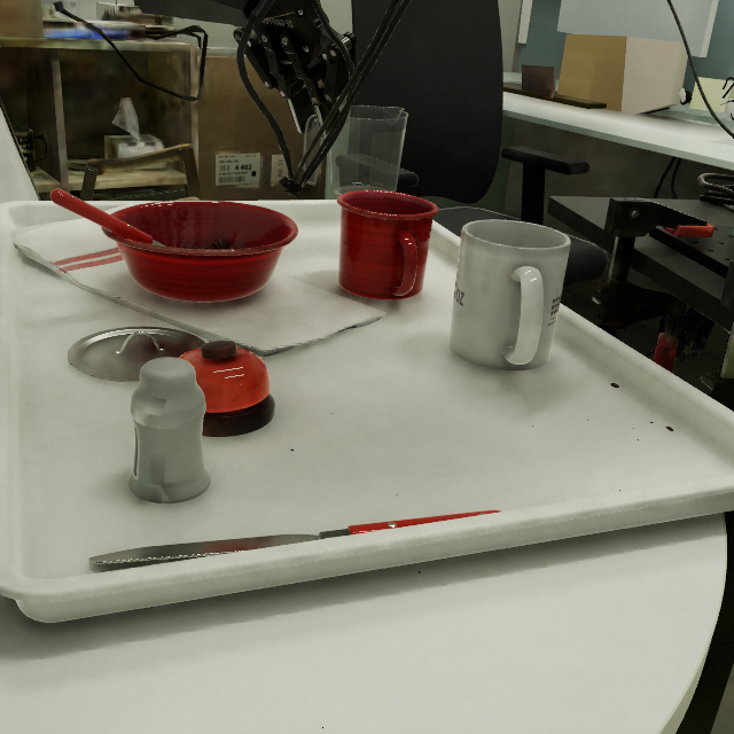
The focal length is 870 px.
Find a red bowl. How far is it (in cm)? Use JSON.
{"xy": [159, 279], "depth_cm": 70.8}
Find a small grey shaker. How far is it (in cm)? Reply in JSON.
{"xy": [176, 450], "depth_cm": 45.5}
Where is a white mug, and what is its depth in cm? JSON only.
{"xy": [508, 256], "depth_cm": 62.4}
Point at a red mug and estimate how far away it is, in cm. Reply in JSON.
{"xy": [397, 229], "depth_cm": 75.5}
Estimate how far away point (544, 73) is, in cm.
242.5
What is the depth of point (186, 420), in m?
0.449
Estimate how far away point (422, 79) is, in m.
2.067
